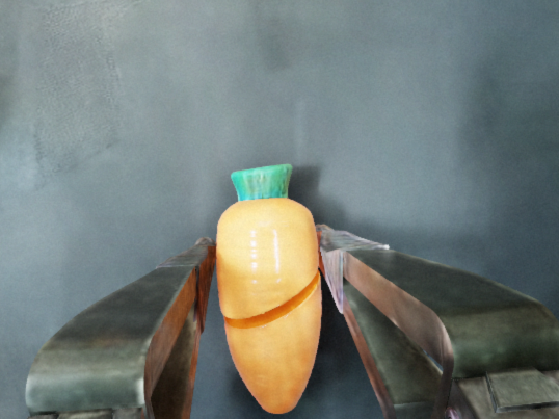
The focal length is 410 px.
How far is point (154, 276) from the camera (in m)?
0.110
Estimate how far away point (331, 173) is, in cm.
15.9
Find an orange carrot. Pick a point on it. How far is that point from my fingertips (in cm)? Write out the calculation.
Where the fingertips would meet: at (264, 241), depth ≈ 14.9 cm
Orange carrot: at (271, 257), depth ≈ 12.0 cm
Ahead = object depth - fingertip depth = 12.0 - 14.9 = -2.9 cm
Right of the fingertips ≈ 0.1 cm
Down from the fingertips ≈ 0.1 cm
Distance = √(ahead² + right² + down²) = √((-2.9)² + 0.1² + 0.1²) = 2.9 cm
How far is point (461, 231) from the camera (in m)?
0.160
